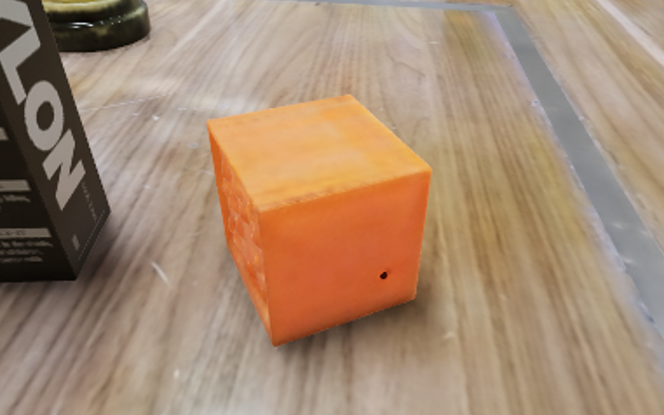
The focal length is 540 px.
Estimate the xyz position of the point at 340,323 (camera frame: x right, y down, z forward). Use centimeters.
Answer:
(0.3, 3.9, 17.8)

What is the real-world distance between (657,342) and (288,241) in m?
0.127

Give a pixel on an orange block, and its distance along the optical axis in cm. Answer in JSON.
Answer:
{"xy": [293, 182], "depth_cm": 14.9}

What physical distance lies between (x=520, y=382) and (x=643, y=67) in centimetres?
30.5

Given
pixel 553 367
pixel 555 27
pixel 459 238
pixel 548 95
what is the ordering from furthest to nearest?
pixel 555 27, pixel 548 95, pixel 459 238, pixel 553 367

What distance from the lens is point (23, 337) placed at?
0.566ft

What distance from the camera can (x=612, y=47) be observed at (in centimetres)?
40.4

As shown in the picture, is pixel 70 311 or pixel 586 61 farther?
pixel 586 61

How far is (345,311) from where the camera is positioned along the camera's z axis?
175 millimetres

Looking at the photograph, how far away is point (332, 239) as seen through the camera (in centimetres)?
15.5

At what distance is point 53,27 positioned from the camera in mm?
361

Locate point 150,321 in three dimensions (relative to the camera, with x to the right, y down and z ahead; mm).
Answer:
(-60, 38, 179)

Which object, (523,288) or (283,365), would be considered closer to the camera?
(283,365)

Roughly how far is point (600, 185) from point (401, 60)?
0.565 feet

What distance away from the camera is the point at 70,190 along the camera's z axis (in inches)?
7.47

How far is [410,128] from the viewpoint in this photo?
29.4 centimetres

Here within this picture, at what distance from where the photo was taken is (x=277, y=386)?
0.159 metres

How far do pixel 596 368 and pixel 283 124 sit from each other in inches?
4.95
